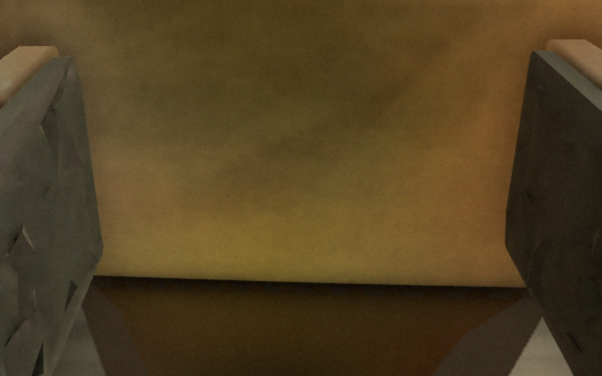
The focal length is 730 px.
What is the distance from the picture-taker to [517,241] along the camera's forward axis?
0.262 ft

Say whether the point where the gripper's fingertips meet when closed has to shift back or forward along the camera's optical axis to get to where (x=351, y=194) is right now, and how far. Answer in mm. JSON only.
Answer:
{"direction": "forward", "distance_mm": 25}

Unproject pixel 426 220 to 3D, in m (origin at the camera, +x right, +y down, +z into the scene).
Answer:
(0.019, 0.005, 0.111)

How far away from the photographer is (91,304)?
121 millimetres

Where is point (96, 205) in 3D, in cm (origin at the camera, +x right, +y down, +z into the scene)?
(-2.3, 0.2, 8.2)

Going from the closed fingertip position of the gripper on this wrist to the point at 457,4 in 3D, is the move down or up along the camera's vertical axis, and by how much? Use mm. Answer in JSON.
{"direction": "up", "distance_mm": 17}

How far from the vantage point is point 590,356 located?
0.061 metres

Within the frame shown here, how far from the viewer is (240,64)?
0.088 meters

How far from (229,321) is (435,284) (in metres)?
0.036

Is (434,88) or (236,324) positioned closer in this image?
(434,88)

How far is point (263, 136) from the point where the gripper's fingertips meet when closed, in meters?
0.018

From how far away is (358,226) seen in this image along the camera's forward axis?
11.2cm

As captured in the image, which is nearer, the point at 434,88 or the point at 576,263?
the point at 576,263

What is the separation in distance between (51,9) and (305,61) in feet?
0.098

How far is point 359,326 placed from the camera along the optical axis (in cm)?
12.1

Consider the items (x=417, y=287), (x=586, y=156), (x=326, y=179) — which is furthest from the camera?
(x=417, y=287)

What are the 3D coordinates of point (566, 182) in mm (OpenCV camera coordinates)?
(24, 0, 66)

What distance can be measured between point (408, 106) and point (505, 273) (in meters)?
0.043

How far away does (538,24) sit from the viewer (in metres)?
0.084

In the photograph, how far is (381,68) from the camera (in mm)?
88

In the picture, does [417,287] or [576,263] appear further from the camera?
[417,287]

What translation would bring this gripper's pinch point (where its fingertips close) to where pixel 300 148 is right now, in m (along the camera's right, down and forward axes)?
(0.000, -0.002, 0.018)

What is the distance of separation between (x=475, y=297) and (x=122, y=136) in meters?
0.066

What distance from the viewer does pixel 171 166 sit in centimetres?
10.2

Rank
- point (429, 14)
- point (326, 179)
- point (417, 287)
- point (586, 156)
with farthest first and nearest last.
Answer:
point (417, 287) > point (326, 179) > point (429, 14) > point (586, 156)
